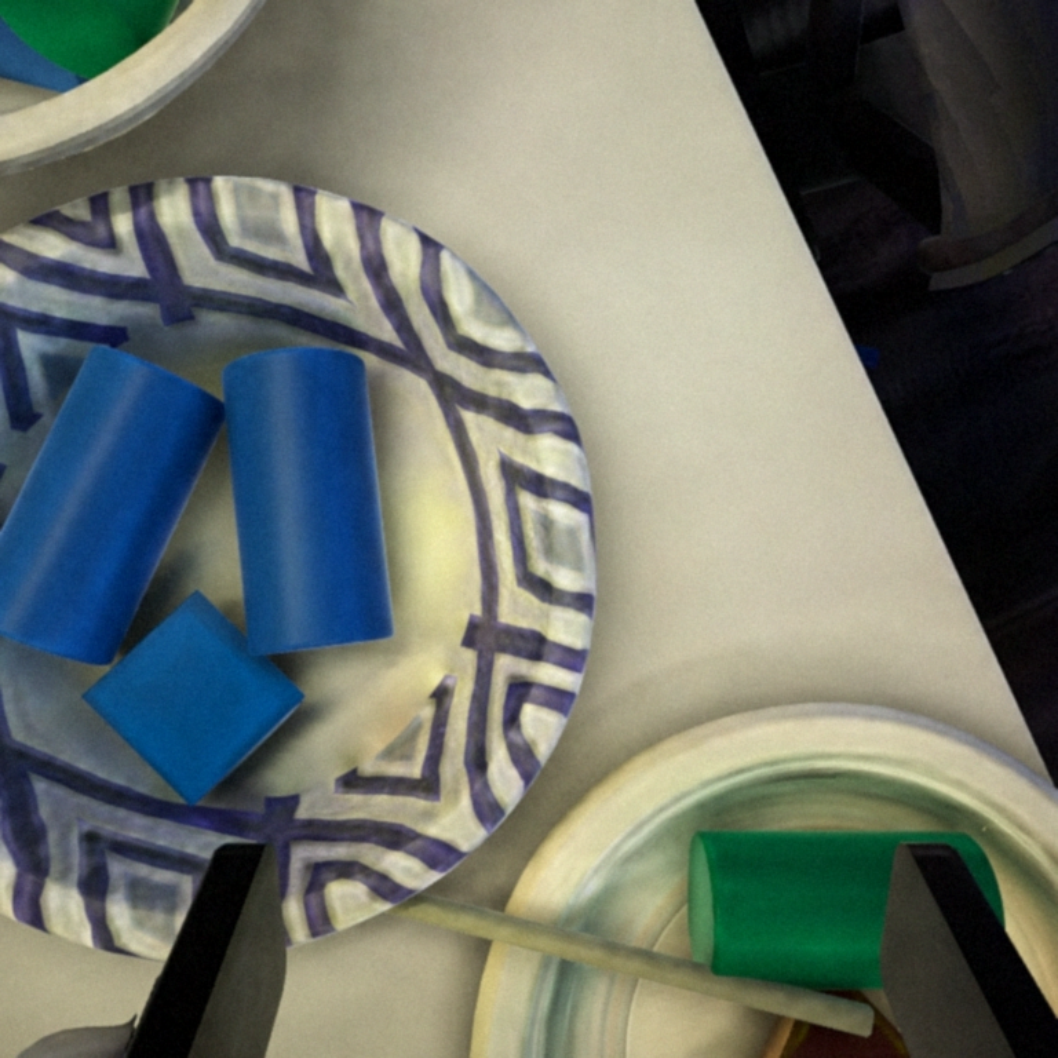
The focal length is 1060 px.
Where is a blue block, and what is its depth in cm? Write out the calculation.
Pixel: (306, 451)
Endpoints: (289, 348), (322, 647)
Size in the image = √((322 − 289)² + (647 − 348)²) = 301 px
Physical size ≈ 6.0 cm
Depth = focal length × physical size / size in the image = 1060 × 6.0 / 301 = 21.1 cm
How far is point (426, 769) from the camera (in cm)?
21.2
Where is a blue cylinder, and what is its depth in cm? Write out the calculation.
Pixel: (113, 504)
Endpoints: (33, 647), (163, 369)
Size in the image = √((163 − 33)² + (647 − 369)²) = 307 px
Physical size ≈ 5.9 cm
Depth = focal length × physical size / size in the image = 1060 × 5.9 / 307 = 20.4 cm
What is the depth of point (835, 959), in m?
0.210
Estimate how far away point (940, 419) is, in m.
1.038
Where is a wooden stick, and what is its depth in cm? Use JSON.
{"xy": [598, 947], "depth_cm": 21.2}
